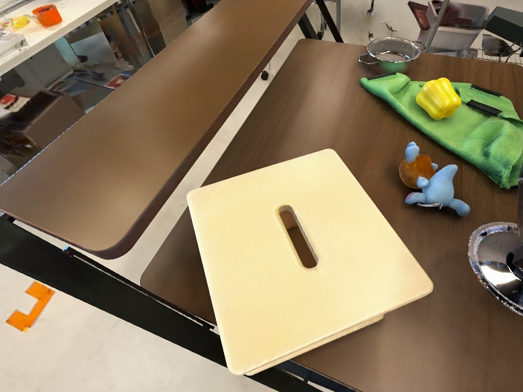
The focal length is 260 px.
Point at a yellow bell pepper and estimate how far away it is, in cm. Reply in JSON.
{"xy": [442, 100], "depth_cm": 40.2}
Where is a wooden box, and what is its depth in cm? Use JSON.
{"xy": [338, 254], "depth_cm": 19.9}
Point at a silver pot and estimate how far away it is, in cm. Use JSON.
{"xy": [400, 57], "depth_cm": 55.1}
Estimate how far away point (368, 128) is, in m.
0.43
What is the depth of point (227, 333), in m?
0.17
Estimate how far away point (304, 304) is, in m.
0.18
